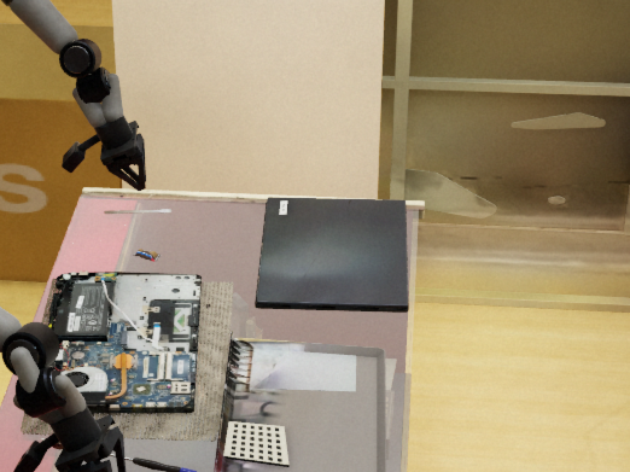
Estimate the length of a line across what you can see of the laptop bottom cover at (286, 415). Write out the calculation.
Physical size ~ 24.5 cm
Opposite edges: (222, 408), (386, 426)
Size in pixels = sqrt((386 - 222)**2 + (426 - 408)**2) = 165 px
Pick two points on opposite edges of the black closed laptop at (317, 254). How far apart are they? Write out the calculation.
Physical size ~ 24.7 cm
Opposite edges: (260, 253), (407, 256)
Size in pixels = sqrt((407 - 260)**2 + (256 - 253)**2) = 147 px
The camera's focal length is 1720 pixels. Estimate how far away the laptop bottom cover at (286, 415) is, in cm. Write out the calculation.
Distance from the camera = focal length * physical size / size in pixels = 1720 * 24.5 / 165 = 255.4 cm
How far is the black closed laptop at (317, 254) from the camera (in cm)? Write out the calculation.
Distance from the camera = focal length * physical size / size in pixels = 1720 * 24.7 / 147 = 289.0 cm
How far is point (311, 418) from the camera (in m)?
2.56
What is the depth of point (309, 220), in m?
3.00
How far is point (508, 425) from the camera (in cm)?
395.6
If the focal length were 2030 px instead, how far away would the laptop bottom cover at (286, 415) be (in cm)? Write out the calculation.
Distance from the camera = focal length * physical size / size in pixels = 2030 * 24.5 / 165 = 301.4 cm
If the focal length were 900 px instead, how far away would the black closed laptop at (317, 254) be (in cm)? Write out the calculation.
Distance from the camera = focal length * physical size / size in pixels = 900 * 24.7 / 147 = 151.2 cm
